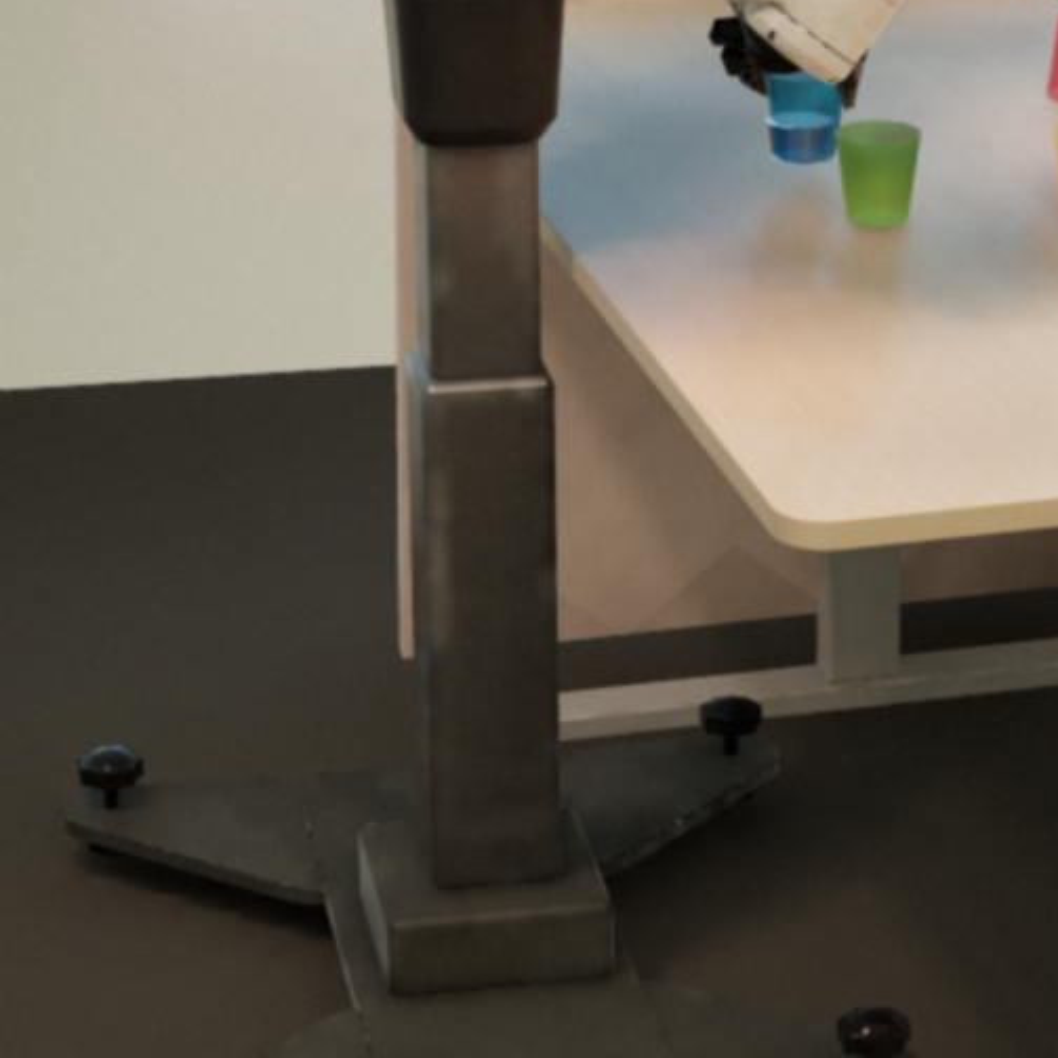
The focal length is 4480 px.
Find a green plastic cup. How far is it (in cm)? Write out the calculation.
Pixel: (880, 200)
Endpoints: (841, 174), (914, 174)
Span in the image = 914 - 841 = 73 px
Physical span: about 6.6 cm
Distance from the camera = focal length * physical span / span in the image = 4480 * 6.6 / 73 = 405.0 cm
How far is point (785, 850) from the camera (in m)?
4.53
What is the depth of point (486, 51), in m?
3.83
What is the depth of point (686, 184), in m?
4.16
